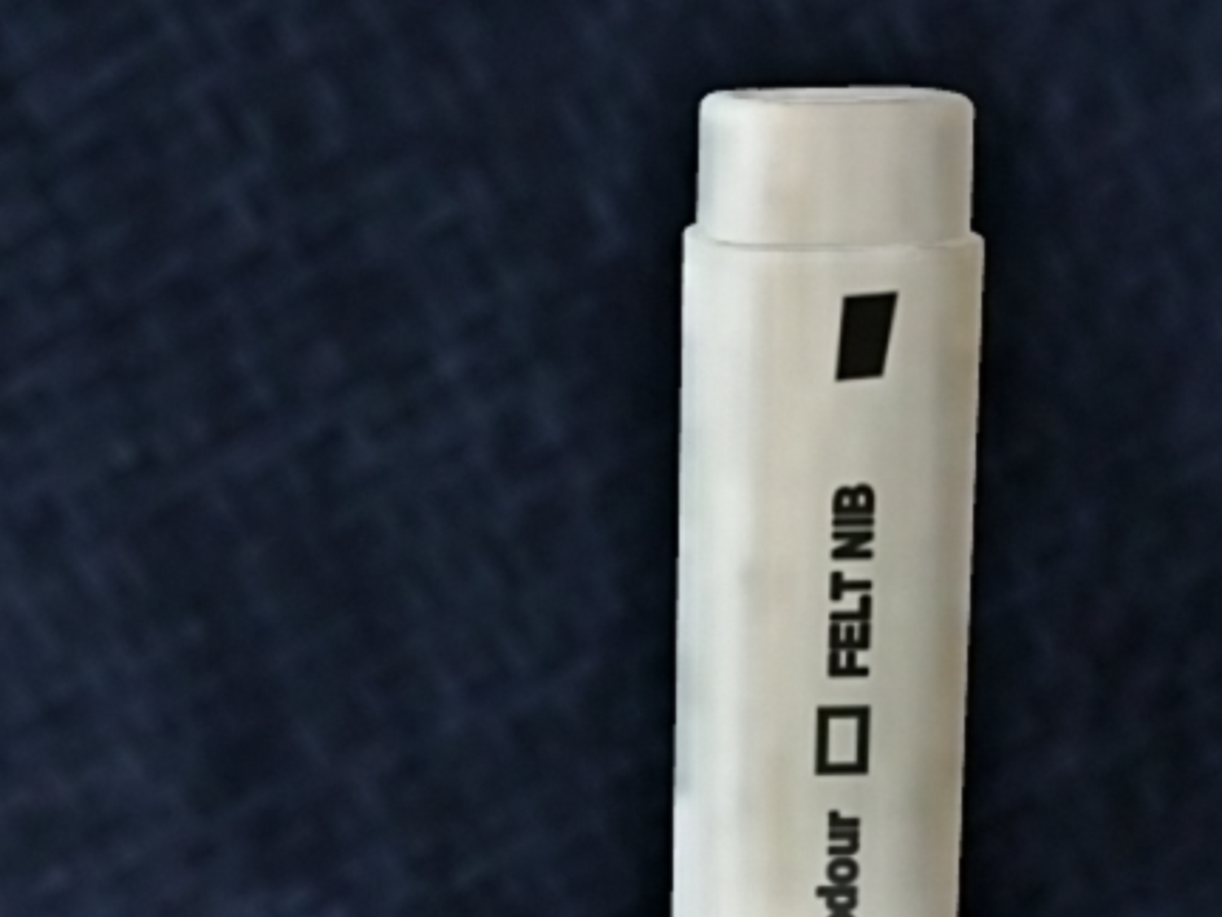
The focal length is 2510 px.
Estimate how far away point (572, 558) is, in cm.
16.2
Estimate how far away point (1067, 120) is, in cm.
15.6
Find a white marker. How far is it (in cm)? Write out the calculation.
Position in the image: (767, 873)
Endpoints: (676, 763), (961, 774)
Apparent span = √((961 − 676)² + (774 − 763)²) = 285 px
True span ≈ 1.7 cm
Distance from the camera = focal length × true span ÷ apparent span = 2510 × 1.7 ÷ 285 = 15.0 cm
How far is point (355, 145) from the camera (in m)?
0.15
